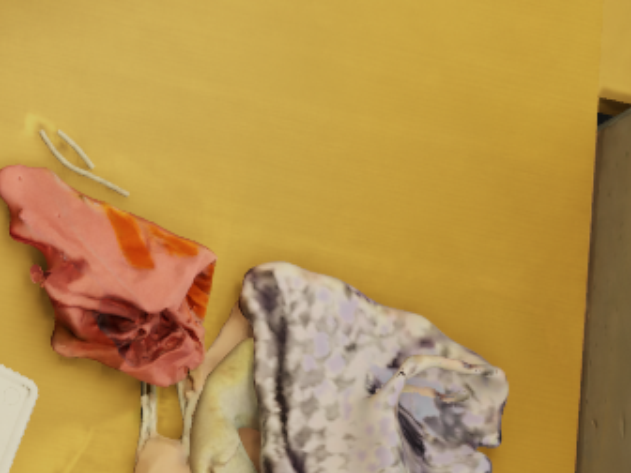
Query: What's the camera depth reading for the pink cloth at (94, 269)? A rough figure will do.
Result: 15 ft
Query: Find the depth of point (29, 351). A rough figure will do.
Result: 15 ft
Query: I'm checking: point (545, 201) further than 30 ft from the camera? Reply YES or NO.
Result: NO
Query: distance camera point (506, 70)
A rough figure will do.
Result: 16 ft
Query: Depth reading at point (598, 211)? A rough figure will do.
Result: 16 ft
